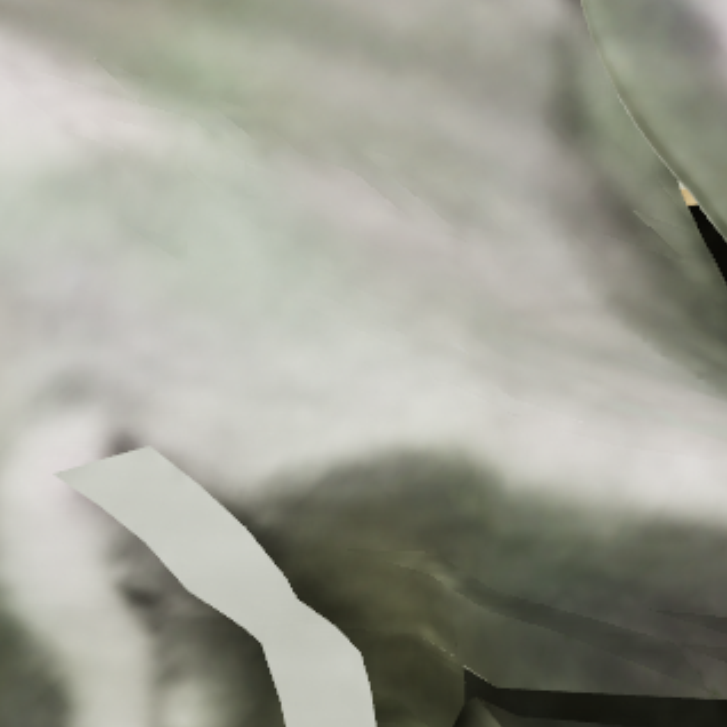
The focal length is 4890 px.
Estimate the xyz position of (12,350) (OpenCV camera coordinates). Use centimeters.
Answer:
(-4.3, -0.2, 59.7)

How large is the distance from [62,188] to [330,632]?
6.4 cm

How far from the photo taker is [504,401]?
23.70 inches

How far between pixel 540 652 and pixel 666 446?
34 mm

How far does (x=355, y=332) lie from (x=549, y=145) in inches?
2.12

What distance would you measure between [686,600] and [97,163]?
0.091 metres

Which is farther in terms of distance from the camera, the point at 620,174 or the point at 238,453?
the point at 620,174

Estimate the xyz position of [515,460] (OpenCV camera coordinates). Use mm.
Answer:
(19, 12, 597)

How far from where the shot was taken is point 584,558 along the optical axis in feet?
1.972

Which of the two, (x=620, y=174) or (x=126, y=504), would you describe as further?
(x=620, y=174)

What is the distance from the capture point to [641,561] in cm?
60.1

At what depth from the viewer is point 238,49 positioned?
0.634 meters

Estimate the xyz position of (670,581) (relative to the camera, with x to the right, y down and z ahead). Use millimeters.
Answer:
(38, 27, 603)

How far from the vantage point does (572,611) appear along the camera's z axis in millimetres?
609

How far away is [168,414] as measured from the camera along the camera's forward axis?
23.43 inches

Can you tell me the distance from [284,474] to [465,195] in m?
0.055

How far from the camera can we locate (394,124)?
63.4 centimetres

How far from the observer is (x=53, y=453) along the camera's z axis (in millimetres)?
597

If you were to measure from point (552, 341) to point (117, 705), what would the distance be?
0.239 feet

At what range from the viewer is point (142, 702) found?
62.6cm
